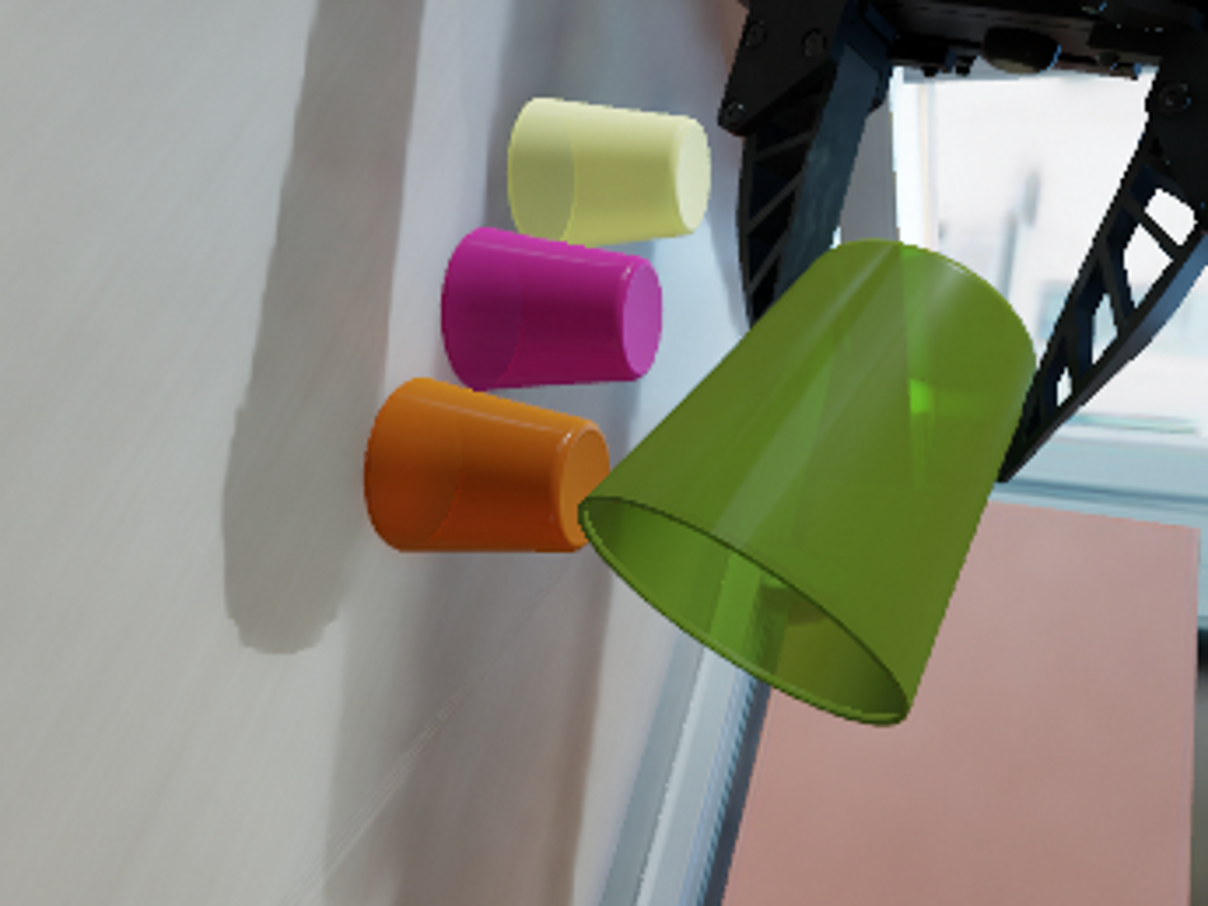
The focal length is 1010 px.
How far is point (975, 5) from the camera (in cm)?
20.1
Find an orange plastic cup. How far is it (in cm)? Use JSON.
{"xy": [484, 442], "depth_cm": 39.7}
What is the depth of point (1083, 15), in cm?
18.9
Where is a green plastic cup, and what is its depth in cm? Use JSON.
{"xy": [852, 568], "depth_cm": 17.2}
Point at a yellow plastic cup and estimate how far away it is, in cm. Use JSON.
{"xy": [614, 155], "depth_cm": 46.9}
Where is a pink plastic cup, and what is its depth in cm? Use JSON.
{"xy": [505, 337], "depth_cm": 44.0}
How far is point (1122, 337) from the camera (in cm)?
19.3
